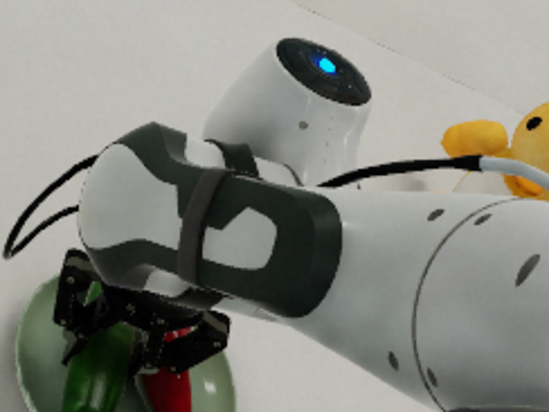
Q1. What is the Euclidean distance between point (529, 120) and point (158, 5)?
1. 2.6 ft 2. 1.3 ft
A1. 2. 1.3 ft

Q2. What is the Euclidean distance between point (142, 212) and point (460, 325)?
1. 1.7 ft 2. 0.8 ft 3. 1.2 ft 4. 2.4 ft
A2. 2. 0.8 ft

Q3. What is the Euclidean distance between point (266, 350) and point (163, 12)?
1. 0.9 ft 2. 1.3 ft 3. 2.0 ft
A3. 2. 1.3 ft

Q4. Would you say point (460, 325) lies more than 3.3 ft from where the camera is?
1. Yes 2. No
A4. 2. No

Q5. Which is further into the scene, point (266, 350) or point (163, 12)?
1. point (163, 12) 2. point (266, 350)
A5. 1. point (163, 12)

Q6. Tell me if point (142, 212) is farther away than point (529, 120).
1. No 2. Yes
A6. 1. No

Q7. What's the distance to point (30, 178) from the camera position?
1. 15.3 ft 2. 7.9 ft 3. 4.1 ft
A7. 3. 4.1 ft

Q8. Please tell me the depth of point (158, 5) as seen from the camera.
1. 2.5 ft 2. 4.9 ft
A8. 2. 4.9 ft

